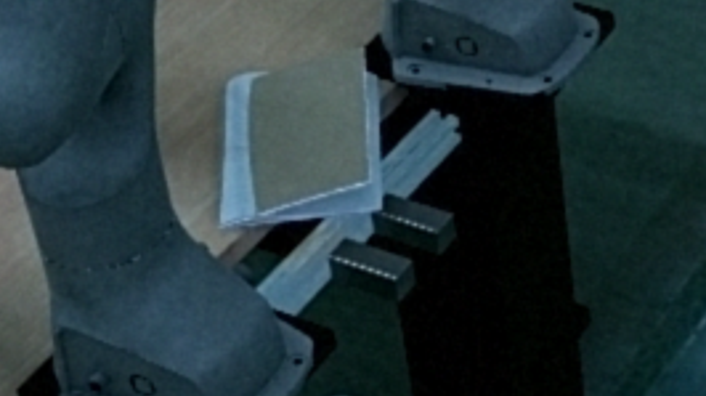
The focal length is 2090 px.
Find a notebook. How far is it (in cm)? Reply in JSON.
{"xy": [277, 144], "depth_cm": 197.0}
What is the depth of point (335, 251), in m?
1.918
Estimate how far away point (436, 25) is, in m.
2.019
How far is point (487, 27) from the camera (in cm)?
199.8
